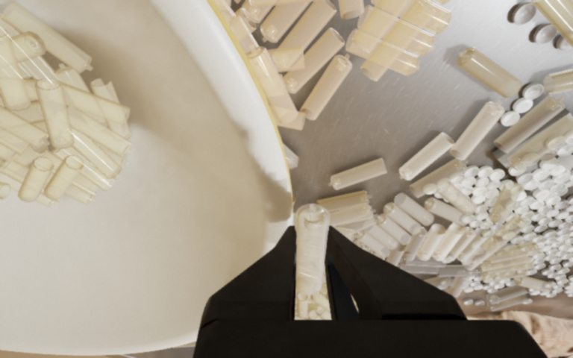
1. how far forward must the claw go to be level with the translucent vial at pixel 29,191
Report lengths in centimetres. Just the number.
11.3
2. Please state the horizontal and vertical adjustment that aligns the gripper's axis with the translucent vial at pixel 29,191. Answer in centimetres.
left: 22.2, down: 3.7
